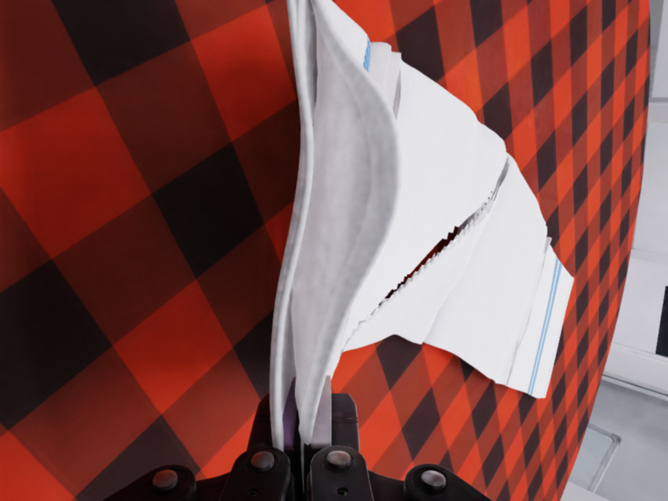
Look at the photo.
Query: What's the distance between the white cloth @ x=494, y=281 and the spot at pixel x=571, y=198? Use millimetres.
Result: Approx. 213 millimetres.
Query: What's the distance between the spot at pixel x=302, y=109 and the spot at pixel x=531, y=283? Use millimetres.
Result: Approx. 408 millimetres.
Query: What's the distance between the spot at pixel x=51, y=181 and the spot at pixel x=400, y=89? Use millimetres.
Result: Approx. 155 millimetres.
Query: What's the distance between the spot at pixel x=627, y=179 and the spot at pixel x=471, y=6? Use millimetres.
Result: Approx. 478 millimetres.
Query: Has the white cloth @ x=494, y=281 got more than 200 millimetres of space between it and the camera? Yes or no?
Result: Yes.
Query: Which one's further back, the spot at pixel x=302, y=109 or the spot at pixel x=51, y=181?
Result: The spot at pixel x=51, y=181.
